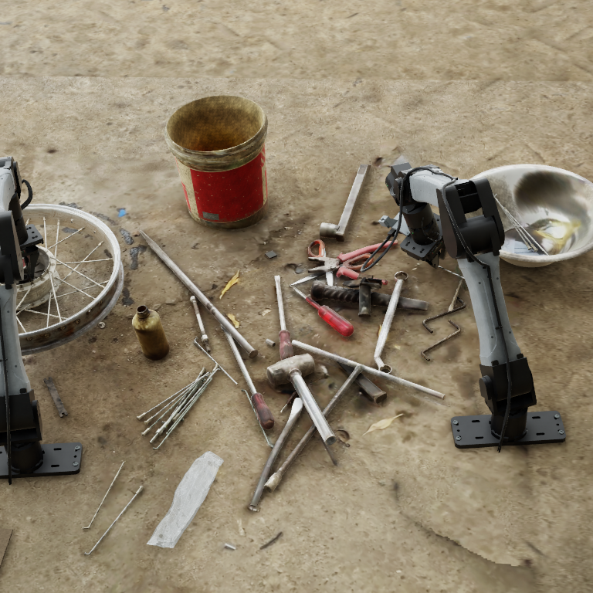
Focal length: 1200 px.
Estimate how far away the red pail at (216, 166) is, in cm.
267.3
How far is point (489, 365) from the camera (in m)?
2.102
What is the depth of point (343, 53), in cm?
322.3
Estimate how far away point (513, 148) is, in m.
2.847
